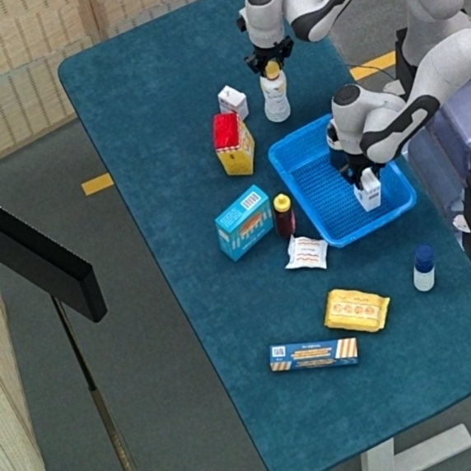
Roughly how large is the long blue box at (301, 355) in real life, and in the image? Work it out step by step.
Actual size ≈ 21.4 cm
Endpoints: (270, 358), (356, 350)
Size in the image = sqrt((356 - 270)^2 + (358 - 350)^2) = 86 px
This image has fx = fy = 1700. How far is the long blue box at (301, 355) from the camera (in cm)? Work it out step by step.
Depth = focal length * actual size / size in the image = 1700 * 21.4 / 86 = 423.0 cm
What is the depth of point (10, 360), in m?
4.91
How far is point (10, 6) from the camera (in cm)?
485.5
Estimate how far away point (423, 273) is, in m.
4.25
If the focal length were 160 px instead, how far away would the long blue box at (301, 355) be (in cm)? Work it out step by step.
Depth = focal length * actual size / size in the image = 160 * 21.4 / 86 = 39.8 cm
